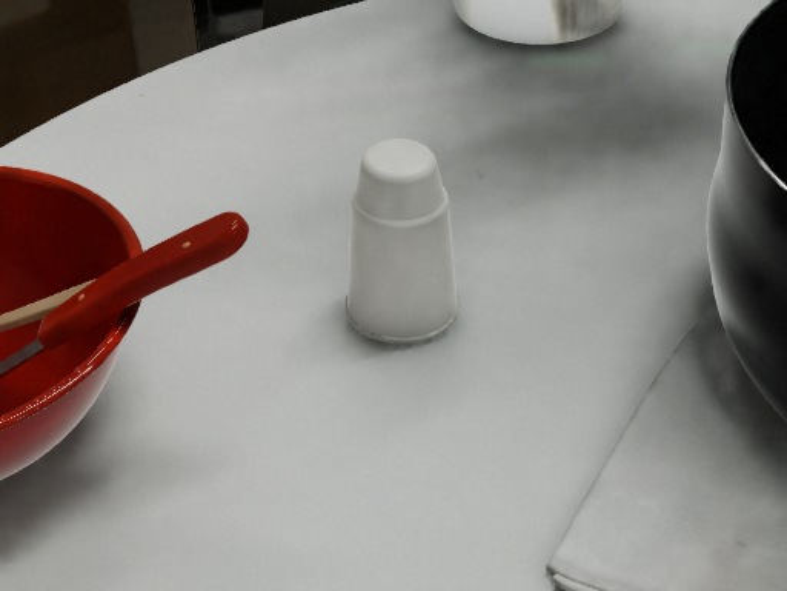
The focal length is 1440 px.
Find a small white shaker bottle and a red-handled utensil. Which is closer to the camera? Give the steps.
Small white shaker bottle: pixel (398, 259), depth ≈ 52.8 cm
Red-handled utensil: pixel (106, 293), depth ≈ 47.2 cm
Compare the depths: 47.2 < 52.8
Answer: red-handled utensil
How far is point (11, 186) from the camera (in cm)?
55.1
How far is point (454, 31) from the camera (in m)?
0.745
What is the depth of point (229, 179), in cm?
64.4
